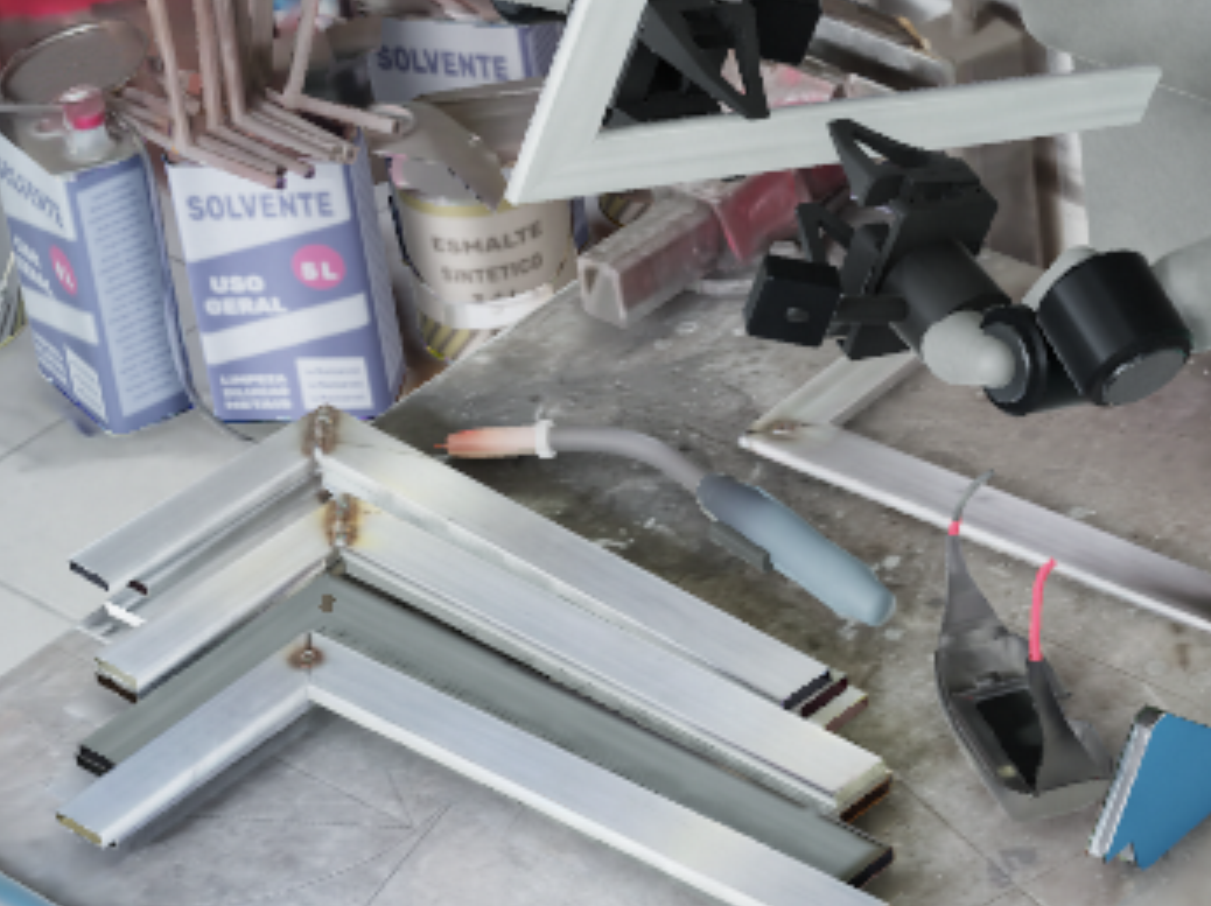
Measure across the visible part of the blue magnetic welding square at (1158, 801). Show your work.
Real size ≈ 8.1 cm
Opposite edges: (1136, 863), (1189, 720)
Size in pixels = √((1189 - 1136)² + (863 - 720)²) = 153 px
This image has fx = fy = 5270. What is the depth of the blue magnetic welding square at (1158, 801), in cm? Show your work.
Depth = focal length × real size / size in pixels = 5270 × 8.1 / 153 = 279.0 cm
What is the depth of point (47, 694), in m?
3.04
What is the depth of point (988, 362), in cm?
268.1
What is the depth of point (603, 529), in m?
3.12
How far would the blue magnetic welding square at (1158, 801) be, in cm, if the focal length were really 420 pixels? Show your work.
Depth = focal length × real size / size in pixels = 420 × 8.1 / 153 = 22.2 cm
